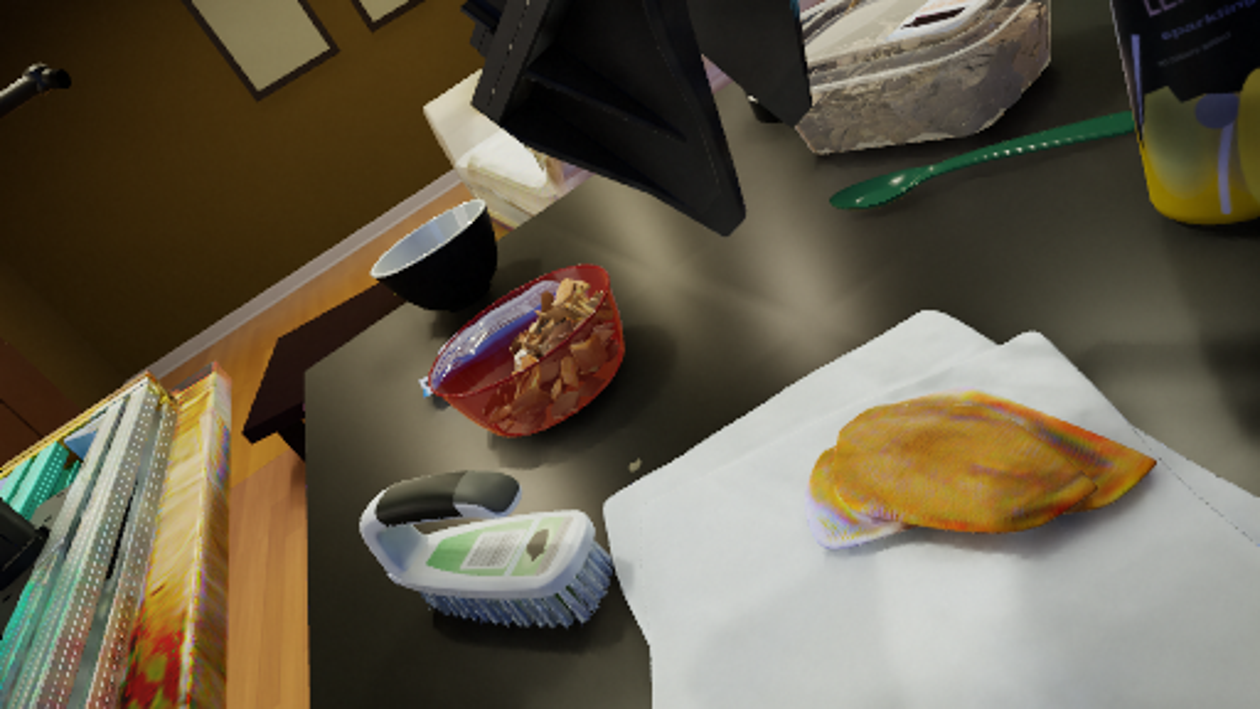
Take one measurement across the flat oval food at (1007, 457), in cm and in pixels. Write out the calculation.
Physical span ≈ 10.0 cm
Edges: (810, 476), (1126, 446)
Span in the image = √((1126 - 810)² + (476 - 446)²) = 317 px
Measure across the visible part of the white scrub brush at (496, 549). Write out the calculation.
Physical span ≈ 10.4 cm
Edges: (364, 510), (607, 583)
Span in the image = √((607 - 364)² + (583 - 510)²) = 254 px
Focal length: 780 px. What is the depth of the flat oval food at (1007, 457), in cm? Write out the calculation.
Distance = focal length · physical span / span in the image = 780 · 10.0 / 317 = 24.6 cm
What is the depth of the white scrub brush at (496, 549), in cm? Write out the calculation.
Distance = focal length · physical span / span in the image = 780 · 10.4 / 254 = 31.9 cm
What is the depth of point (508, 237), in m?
0.800
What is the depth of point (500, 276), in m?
0.705
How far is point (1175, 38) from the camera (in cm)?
26.4
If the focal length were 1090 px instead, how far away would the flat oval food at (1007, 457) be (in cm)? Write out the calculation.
Distance = focal length · physical span / span in the image = 1090 · 10.0 / 317 = 34.4 cm
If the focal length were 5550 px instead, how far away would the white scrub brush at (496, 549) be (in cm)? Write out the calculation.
Distance = focal length · physical span / span in the image = 5550 · 10.4 / 254 = 227.2 cm
